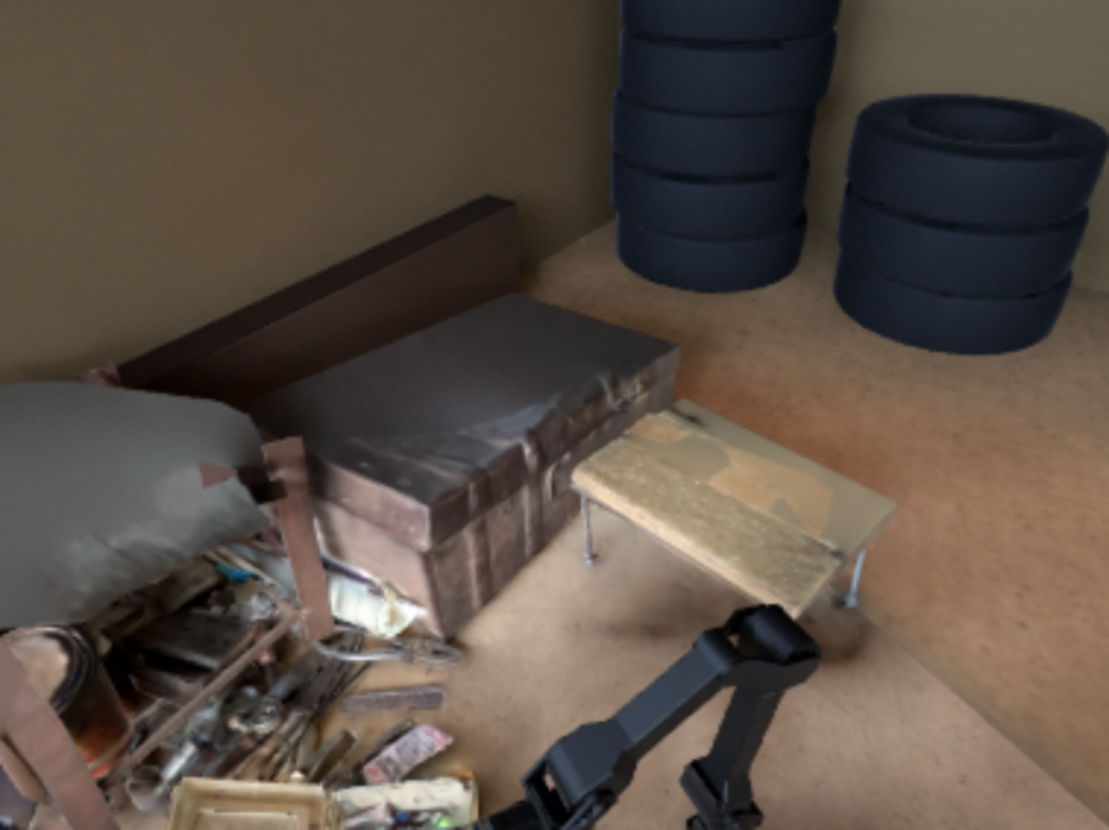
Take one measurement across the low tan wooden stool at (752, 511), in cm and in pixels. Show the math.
True size ≈ 47.8 cm
Endpoints: (575, 466), (873, 542)
Size in pixels = √((873 - 575)² + (542 - 466)²) = 308 px
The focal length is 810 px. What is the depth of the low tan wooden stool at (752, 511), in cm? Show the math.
Depth = focal length · true size / size in pixels = 810 · 47.8 / 308 = 125.7 cm
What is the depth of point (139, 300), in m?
1.51
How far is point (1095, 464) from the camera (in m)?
1.71
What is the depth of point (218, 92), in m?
1.50
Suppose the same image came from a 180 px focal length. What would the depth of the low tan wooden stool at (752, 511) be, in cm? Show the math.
Depth = focal length · true size / size in pixels = 180 · 47.8 / 308 = 27.9 cm
